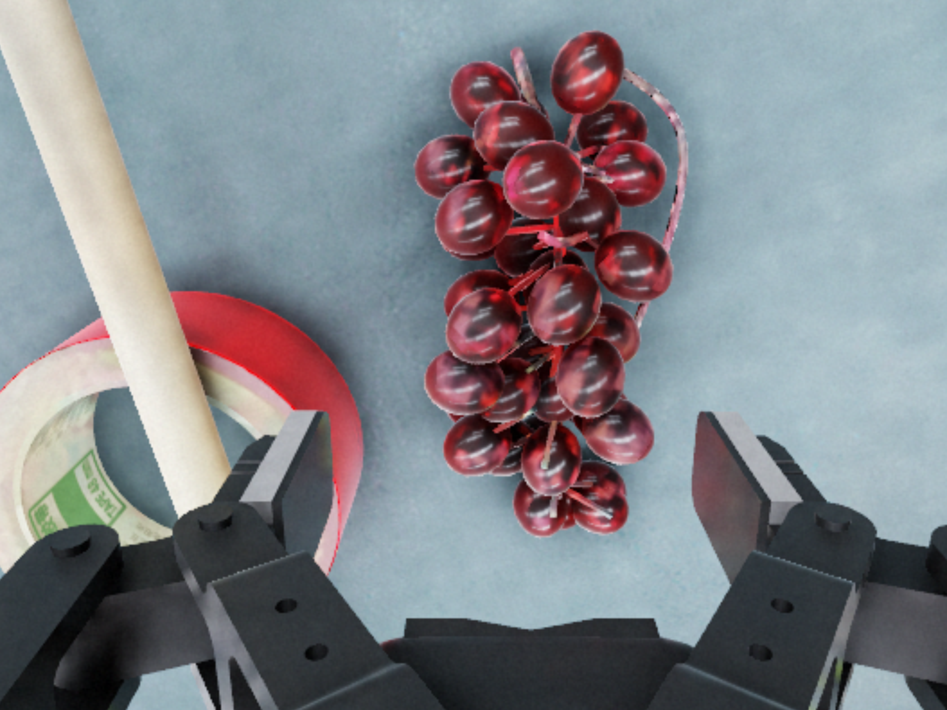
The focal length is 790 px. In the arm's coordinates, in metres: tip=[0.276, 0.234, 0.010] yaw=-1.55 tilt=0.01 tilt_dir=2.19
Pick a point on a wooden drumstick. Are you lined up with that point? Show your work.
Wooden drumstick: at (130, 270)
Where the gripper would land: (507, 329)
Error right in the image ≈ -0.089 m
Error up in the image ≈ 0.029 m
Image right, in the arm's axes = (cos(yaw), sin(yaw)) = (cos(-1.55), sin(-1.55)) = (0.021, -1.000)
Image up, in the arm's axes = (-sin(yaw), cos(yaw)) = (1.000, 0.021)
Move = error right * image right + error up * image up = -0.089 * (0.021, -1.000) + 0.029 * (1.000, 0.021) = (0.027, 0.090) m
Goal = tip + move = (0.276, 0.234) + (0.027, 0.090) = (0.303, 0.324) m
Distance to move = sqrt(0.027^2 + 0.090^2) = 0.094 m
Lined up (within 0.02 m)? 0.094 >= 0.02, so no
